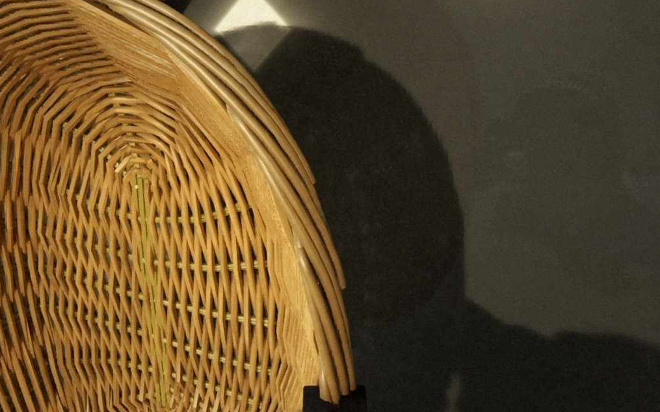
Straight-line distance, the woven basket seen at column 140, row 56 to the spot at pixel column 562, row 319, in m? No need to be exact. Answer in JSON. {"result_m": 0.20}
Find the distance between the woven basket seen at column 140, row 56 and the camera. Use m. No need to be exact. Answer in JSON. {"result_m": 0.17}
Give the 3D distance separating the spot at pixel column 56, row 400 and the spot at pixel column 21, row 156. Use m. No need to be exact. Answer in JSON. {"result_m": 0.10}
